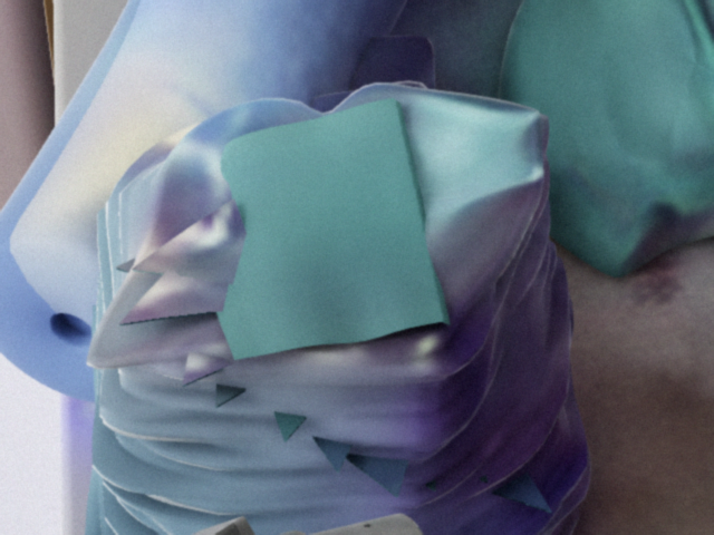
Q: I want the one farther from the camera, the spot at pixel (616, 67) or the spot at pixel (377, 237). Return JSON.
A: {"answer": "spot at pixel (616, 67)"}
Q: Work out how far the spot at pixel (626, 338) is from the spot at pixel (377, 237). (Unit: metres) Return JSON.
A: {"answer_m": 0.40}
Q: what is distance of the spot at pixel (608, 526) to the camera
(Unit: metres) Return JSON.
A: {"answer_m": 1.83}
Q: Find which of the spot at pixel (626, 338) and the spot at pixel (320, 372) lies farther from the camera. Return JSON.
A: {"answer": "spot at pixel (626, 338)"}
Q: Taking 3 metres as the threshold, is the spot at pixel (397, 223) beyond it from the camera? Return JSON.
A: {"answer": false}
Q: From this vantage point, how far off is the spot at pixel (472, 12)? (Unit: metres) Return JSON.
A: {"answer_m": 2.15}
